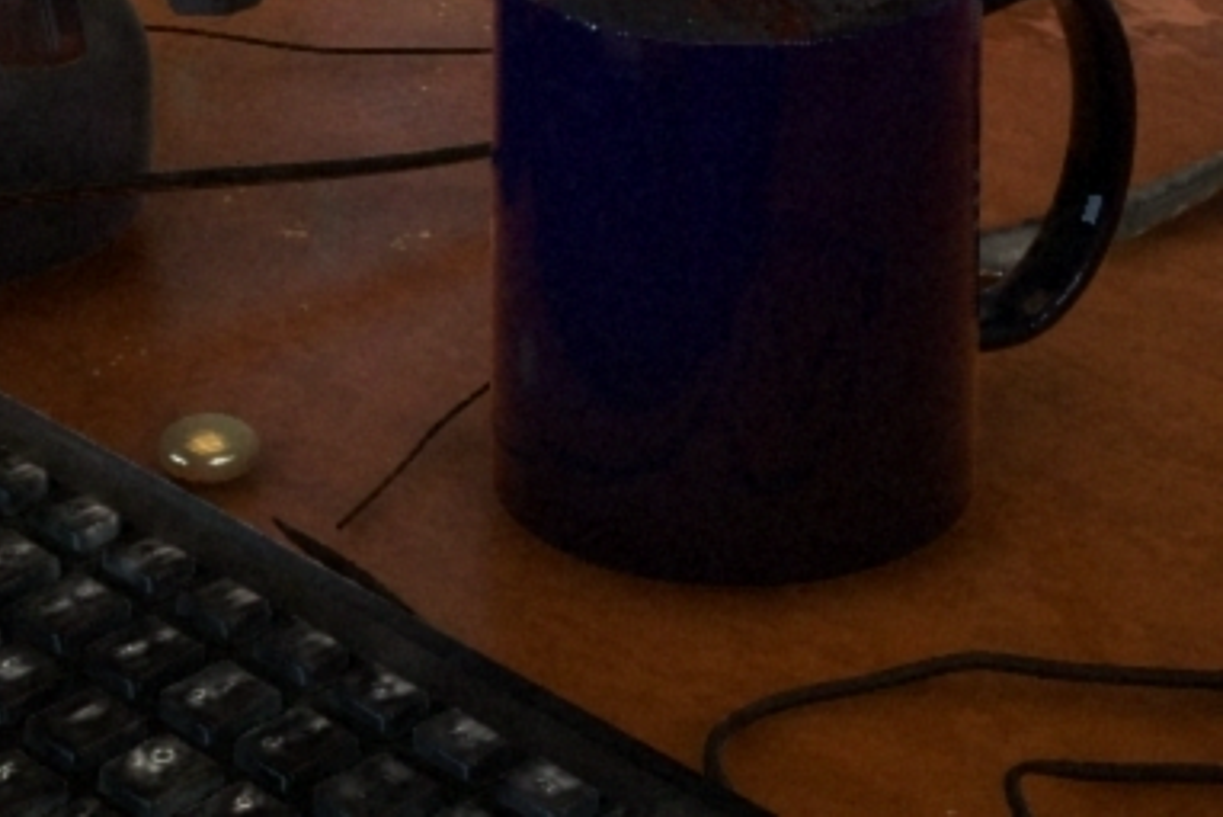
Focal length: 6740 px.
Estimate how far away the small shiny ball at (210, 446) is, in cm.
112.3
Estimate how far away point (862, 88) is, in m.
1.081
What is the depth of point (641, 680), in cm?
108.0
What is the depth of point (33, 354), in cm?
120.0
